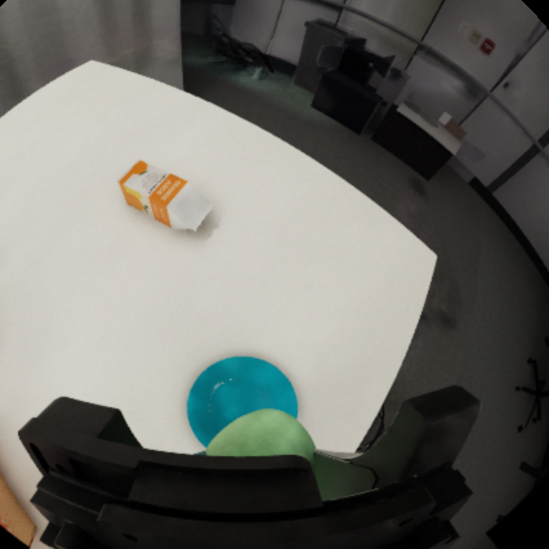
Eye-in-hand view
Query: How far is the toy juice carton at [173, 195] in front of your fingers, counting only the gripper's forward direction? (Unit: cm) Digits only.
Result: 13.8
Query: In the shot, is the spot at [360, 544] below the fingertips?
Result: yes
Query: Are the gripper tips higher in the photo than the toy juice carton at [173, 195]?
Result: no
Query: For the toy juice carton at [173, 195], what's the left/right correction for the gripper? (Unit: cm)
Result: left: 7.7
